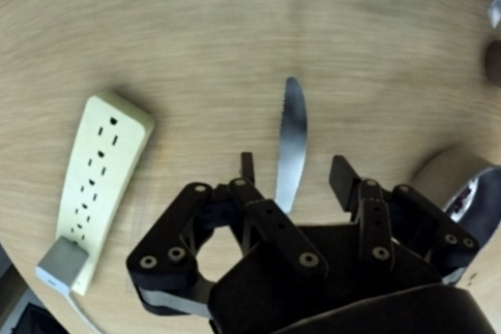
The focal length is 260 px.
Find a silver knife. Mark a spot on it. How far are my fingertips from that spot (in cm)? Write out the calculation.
Where the fingertips would meet: at (291, 164), depth ≈ 16.9 cm
Silver knife: at (292, 173), depth ≈ 19.1 cm
Forward = object depth - fingertip depth = 19.1 - 16.9 = 2.2 cm
Right of the fingertips ≈ 0.6 cm
Down from the fingertips ≈ 0.8 cm
Straight-line distance = sqrt(forward^2 + right^2 + down^2) = sqrt(2.2^2 + 0.6^2 + 0.8^2) = 2.4 cm
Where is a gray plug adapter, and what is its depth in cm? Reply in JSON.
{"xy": [66, 260], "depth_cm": 18.6}
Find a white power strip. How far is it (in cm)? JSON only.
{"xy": [91, 167], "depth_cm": 17.3}
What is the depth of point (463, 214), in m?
0.198
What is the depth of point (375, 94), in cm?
16.7
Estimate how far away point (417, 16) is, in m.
0.142
